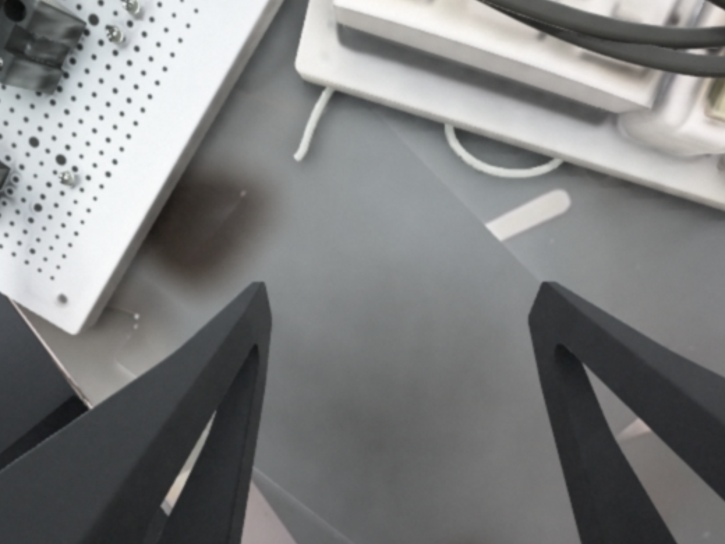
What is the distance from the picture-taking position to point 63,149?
6.37 inches

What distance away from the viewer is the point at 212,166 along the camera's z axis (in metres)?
0.176

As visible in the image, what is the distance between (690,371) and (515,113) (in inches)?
4.63

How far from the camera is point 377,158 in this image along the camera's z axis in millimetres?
175

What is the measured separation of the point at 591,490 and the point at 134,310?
0.192 m

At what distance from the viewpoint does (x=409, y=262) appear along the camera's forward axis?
187 millimetres

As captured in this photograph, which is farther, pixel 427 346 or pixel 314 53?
pixel 427 346

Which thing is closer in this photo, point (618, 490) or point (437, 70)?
point (618, 490)

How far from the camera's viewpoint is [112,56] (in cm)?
15.3

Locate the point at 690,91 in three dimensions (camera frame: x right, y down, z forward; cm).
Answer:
(10.3, -5.7, 13.0)

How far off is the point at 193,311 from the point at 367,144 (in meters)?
0.112

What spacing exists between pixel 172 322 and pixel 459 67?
167 mm

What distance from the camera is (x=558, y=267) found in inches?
7.39

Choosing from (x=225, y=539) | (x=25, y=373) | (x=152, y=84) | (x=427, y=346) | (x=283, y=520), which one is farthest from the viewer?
(x=25, y=373)

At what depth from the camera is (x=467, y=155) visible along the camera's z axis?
17.1 cm

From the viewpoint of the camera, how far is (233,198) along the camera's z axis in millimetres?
180

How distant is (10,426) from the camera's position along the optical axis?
1.805ft

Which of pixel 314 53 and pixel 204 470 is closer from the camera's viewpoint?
pixel 204 470

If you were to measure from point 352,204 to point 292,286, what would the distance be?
4.7 centimetres

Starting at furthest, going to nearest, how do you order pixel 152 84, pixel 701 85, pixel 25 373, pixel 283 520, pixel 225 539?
pixel 25 373 > pixel 283 520 > pixel 152 84 > pixel 701 85 > pixel 225 539

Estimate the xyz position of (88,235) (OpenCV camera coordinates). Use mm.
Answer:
(-115, -16, 171)

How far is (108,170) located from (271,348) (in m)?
0.103

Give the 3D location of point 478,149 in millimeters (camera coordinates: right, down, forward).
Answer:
(49, -52, 174)
